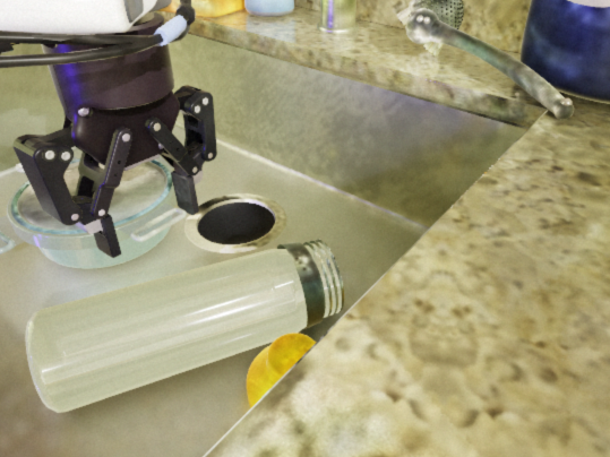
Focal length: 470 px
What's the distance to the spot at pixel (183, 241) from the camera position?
47.6 centimeters

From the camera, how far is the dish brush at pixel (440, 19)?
41.2 centimeters

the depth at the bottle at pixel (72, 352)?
29.4 centimeters

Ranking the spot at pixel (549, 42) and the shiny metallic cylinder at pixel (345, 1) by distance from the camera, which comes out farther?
the shiny metallic cylinder at pixel (345, 1)

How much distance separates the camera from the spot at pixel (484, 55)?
37.8 centimeters

